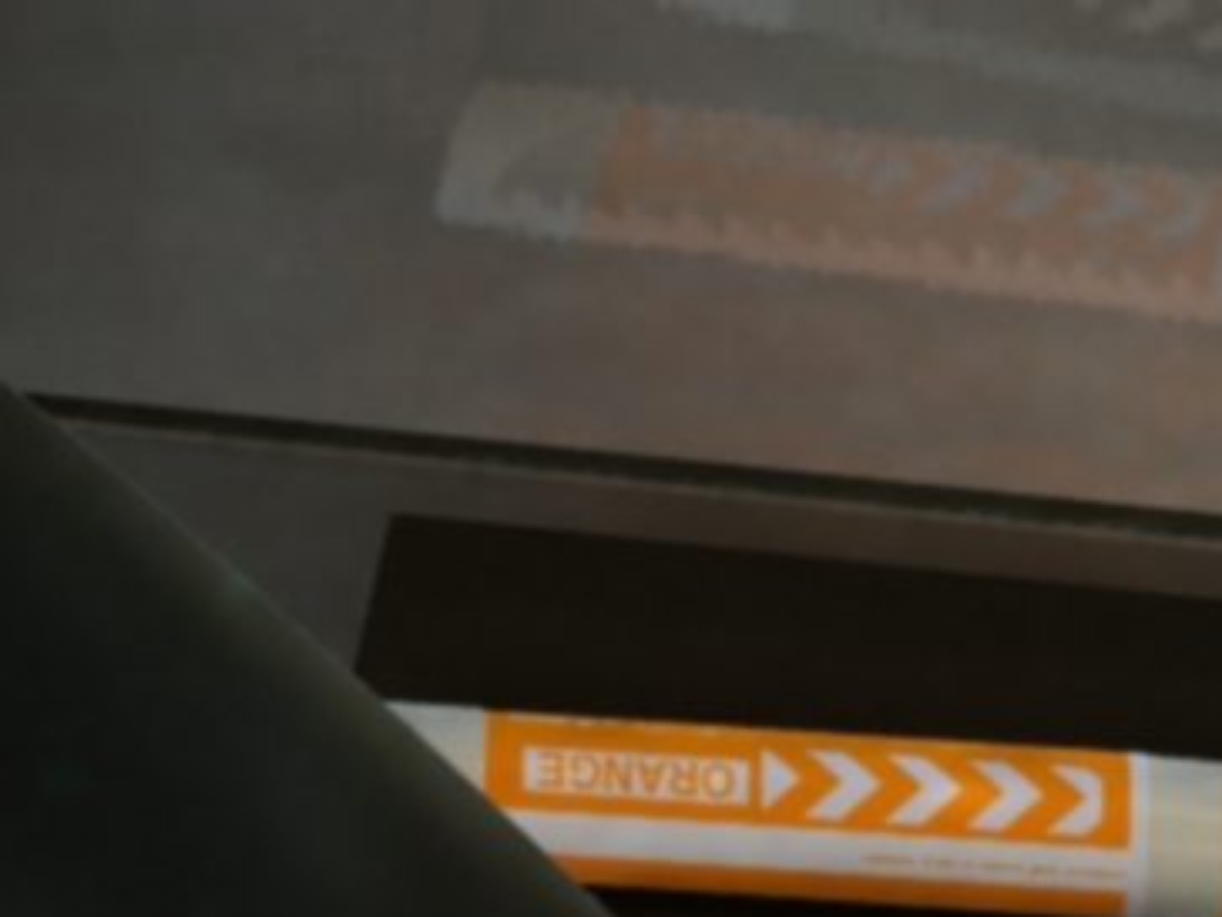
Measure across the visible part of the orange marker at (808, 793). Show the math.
Physical span ≈ 1.7 cm
Endpoints: (802, 896), (813, 732)
Span in the image = √((813 - 802)² + (896 - 732)²) = 164 px
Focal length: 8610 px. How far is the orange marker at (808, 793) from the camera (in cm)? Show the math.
Depth = focal length · physical span / span in the image = 8610 · 1.7 / 164 = 89.2 cm
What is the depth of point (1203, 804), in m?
0.877
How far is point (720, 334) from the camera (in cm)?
87.3
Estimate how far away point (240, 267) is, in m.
0.875
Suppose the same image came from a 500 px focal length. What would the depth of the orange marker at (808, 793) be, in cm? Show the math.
Depth = focal length · physical span / span in the image = 500 · 1.7 / 164 = 5.2 cm
